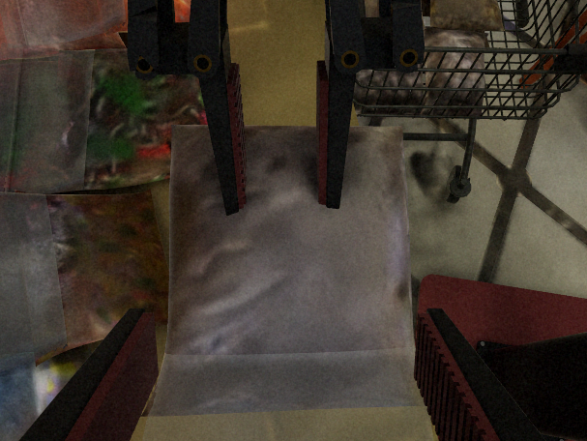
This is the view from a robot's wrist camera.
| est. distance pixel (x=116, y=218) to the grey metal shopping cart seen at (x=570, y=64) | 61.6 cm. |
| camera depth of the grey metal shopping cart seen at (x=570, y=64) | 69.2 cm. |
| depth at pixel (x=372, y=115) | 87.5 cm. |
